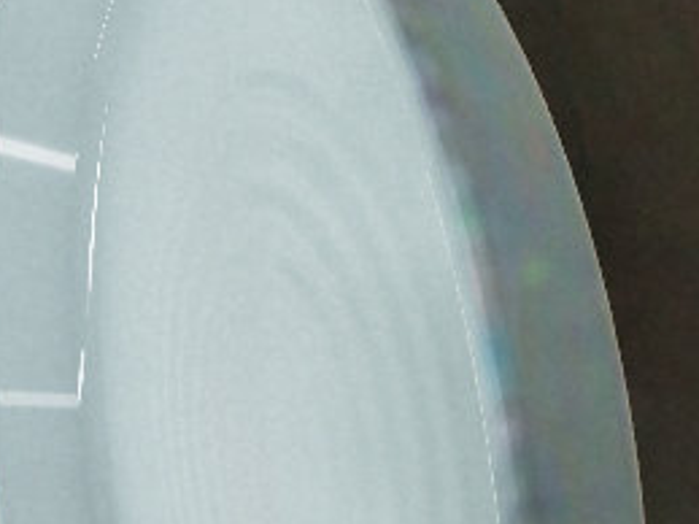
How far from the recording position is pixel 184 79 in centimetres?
25.2

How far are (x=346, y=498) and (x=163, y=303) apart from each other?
70 millimetres

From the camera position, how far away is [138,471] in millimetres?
289

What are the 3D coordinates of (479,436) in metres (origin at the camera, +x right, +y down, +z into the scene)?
(0.014, 0.019, 0.180)

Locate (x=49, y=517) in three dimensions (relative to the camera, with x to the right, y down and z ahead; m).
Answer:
(-0.052, 0.045, 0.305)

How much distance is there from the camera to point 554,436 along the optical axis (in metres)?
0.144

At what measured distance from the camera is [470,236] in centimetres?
14.3

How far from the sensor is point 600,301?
0.155m

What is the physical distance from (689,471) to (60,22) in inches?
4.79

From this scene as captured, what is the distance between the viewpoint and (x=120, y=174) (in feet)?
0.928

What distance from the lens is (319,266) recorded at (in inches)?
8.27

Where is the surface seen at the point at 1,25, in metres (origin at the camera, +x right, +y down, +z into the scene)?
(-0.054, -0.037, 0.276)

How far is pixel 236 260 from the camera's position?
235 millimetres

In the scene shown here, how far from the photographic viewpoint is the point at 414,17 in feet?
0.502

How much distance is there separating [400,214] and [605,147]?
0.193 feet

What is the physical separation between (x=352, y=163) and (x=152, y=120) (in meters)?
0.072
